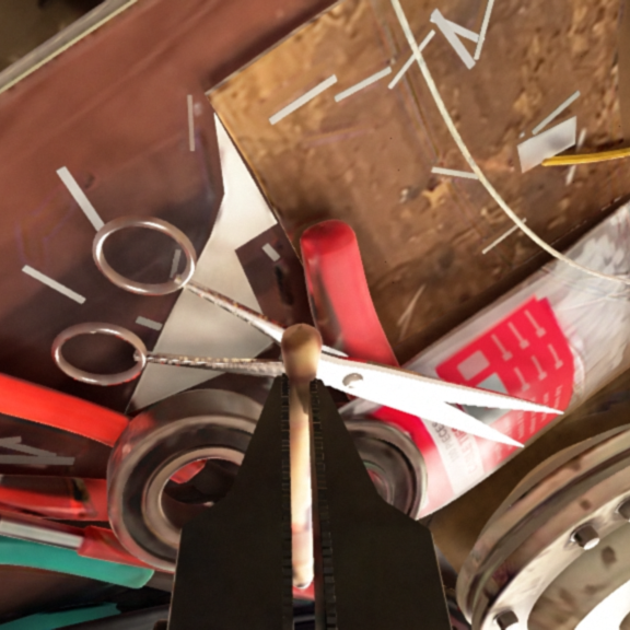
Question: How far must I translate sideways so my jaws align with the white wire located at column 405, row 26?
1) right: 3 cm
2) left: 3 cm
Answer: 1

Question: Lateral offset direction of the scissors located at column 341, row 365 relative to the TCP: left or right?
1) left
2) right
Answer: 2

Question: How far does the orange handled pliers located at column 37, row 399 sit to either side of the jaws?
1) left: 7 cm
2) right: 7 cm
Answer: 1

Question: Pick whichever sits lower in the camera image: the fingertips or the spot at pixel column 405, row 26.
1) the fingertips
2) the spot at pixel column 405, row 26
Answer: 1

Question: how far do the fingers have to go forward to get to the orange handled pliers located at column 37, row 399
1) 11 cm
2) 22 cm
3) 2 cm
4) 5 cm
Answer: 4

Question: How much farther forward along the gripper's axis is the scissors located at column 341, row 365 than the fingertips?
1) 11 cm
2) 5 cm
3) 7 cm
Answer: 3

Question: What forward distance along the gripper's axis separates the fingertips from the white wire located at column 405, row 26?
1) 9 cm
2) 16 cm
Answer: 1

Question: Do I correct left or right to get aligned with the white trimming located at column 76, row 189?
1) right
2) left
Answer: 2

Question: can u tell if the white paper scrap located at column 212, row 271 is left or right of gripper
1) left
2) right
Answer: 1

